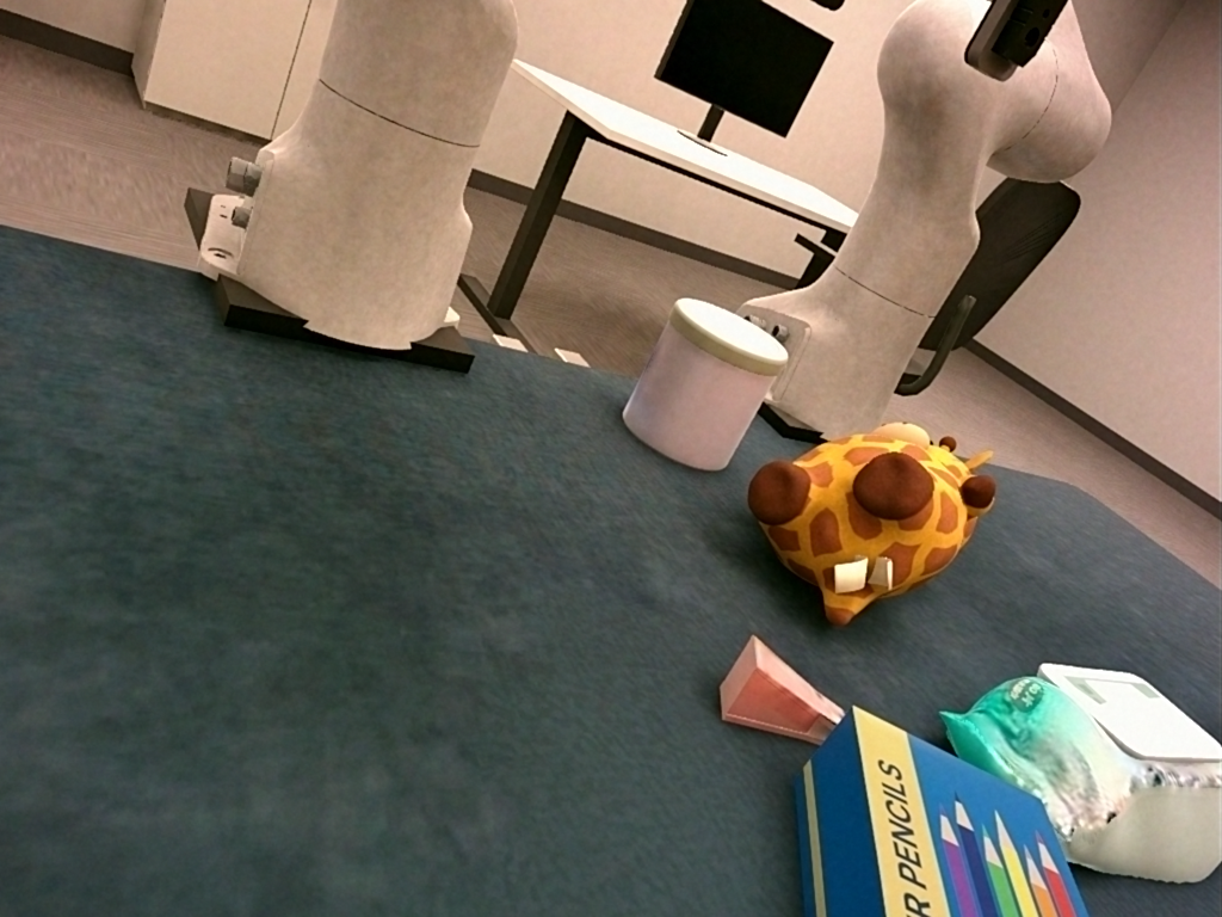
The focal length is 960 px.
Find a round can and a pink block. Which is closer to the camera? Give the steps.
Round can: pixel (711, 417), depth: about 70.8 cm
Pink block: pixel (759, 678), depth: about 45.8 cm
Compare the depths: 45.8 < 70.8
Closer: pink block
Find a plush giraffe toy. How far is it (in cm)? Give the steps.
Position in the image: (871, 527)
Edge pixels: (848, 437), (923, 582)
Span in pixels = sqrt((923 - 848)^2 + (582 - 437)^2) = 163 px
True span: about 10.2 cm
Depth = focal length * true span / span in pixels = 960 * 10.2 / 163 = 60.1 cm
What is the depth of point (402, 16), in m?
0.554
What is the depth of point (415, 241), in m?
0.625
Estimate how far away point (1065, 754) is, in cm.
49.3
